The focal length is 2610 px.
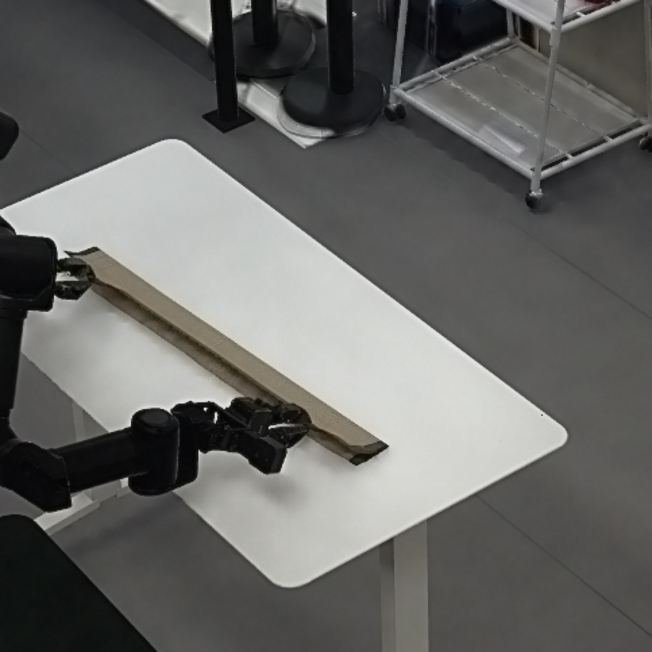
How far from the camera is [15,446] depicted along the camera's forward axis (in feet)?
12.72

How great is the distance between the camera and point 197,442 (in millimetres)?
4097

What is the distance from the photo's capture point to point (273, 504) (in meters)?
4.23

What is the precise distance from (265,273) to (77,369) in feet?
1.37

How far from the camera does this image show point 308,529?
4182mm

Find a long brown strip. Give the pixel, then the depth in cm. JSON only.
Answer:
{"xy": [270, 381], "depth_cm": 446.5}

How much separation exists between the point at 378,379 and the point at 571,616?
2.963 ft

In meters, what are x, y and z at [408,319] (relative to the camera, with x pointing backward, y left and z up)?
(-4.613, -0.145, 0.012)

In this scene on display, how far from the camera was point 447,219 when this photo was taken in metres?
6.25

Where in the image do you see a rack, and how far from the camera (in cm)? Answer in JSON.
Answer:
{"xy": [547, 103], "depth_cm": 611.0}

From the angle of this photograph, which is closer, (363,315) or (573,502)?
(363,315)

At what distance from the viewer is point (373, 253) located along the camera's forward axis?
6.15 meters

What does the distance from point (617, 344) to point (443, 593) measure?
901 millimetres

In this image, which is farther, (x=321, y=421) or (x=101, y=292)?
(x=101, y=292)

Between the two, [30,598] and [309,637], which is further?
[309,637]

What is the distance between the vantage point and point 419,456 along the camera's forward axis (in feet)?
14.16

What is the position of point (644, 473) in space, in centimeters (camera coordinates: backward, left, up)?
(-547.9, -66.7, -30.8)

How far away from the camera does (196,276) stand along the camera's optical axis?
4737 mm

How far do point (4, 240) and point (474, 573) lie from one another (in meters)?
1.69
